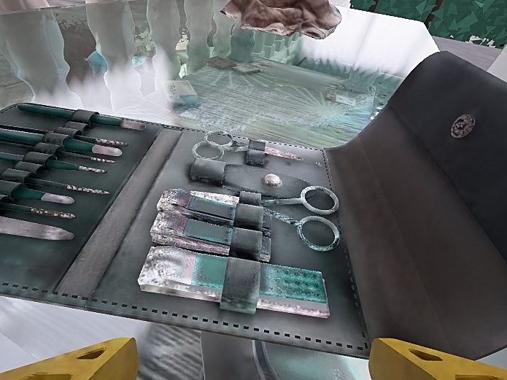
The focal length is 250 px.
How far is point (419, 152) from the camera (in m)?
0.114
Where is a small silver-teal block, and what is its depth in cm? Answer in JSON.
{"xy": [182, 229], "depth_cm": 10.3}
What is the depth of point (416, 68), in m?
0.128
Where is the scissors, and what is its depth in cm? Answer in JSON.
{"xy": [281, 202], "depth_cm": 13.1}
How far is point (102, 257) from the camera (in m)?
0.103
